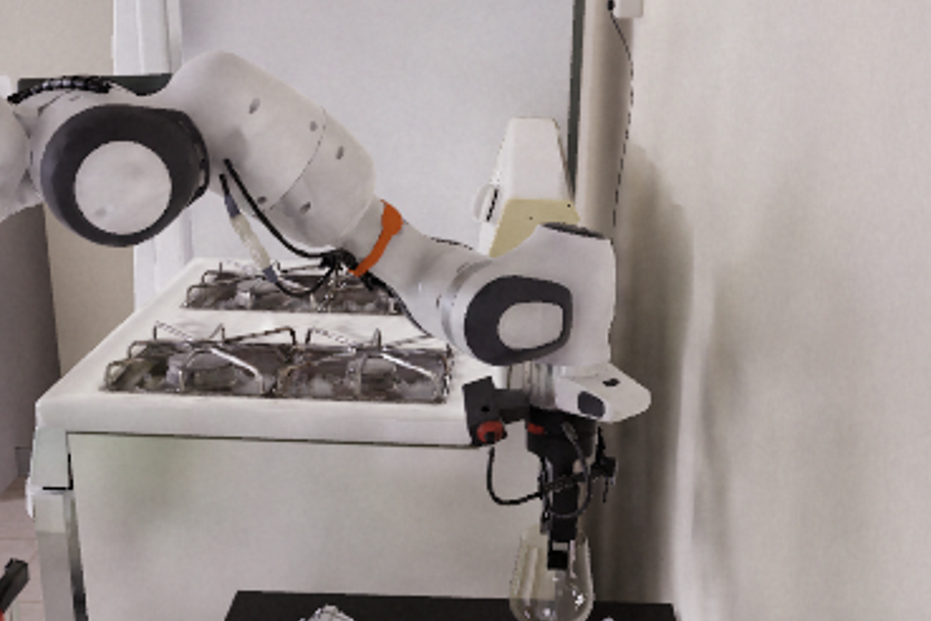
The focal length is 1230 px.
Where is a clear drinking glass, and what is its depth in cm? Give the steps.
Pixel: (541, 586)
Opposite edges: (512, 579), (590, 579)
Span in the image = 590 - 512 = 78 px
Physical span ≈ 8.2 cm
Depth = focal length * physical span / span in the image = 1230 * 8.2 / 78 = 129.3 cm
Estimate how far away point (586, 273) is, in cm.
116.9
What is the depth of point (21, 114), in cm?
92.1
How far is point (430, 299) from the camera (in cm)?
119.1
